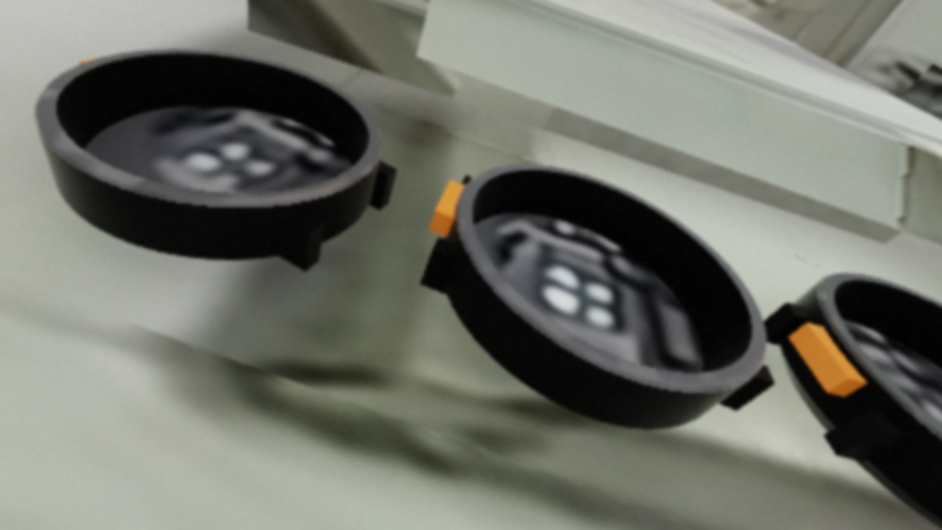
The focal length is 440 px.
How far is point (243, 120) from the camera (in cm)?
8.5
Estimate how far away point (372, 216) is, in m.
0.079
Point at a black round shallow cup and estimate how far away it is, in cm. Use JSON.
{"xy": [640, 274], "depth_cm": 8.1}
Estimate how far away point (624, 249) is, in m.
0.085
